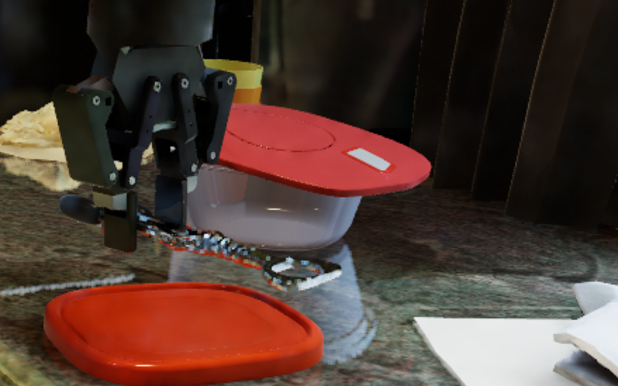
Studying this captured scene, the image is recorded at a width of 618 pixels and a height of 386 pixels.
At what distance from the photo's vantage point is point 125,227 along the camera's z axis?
0.802 m

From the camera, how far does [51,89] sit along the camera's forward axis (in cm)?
147.1

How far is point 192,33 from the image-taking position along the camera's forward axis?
0.778m

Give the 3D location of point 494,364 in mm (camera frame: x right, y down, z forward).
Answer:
(115, 106, 835)

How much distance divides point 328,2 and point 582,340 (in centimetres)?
60.2

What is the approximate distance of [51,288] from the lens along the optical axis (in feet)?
3.056

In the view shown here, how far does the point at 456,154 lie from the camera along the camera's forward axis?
4.286ft

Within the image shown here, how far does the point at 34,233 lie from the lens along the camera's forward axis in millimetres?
1072

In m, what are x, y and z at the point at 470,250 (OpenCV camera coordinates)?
(0.133, 0.047, 1.115)

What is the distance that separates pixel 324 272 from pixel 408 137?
0.633 metres

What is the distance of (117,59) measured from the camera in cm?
77.0

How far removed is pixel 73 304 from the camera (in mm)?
861

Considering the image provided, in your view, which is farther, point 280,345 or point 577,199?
point 577,199

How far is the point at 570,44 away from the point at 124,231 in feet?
1.638

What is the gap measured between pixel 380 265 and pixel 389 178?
88mm

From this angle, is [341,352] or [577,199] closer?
[341,352]
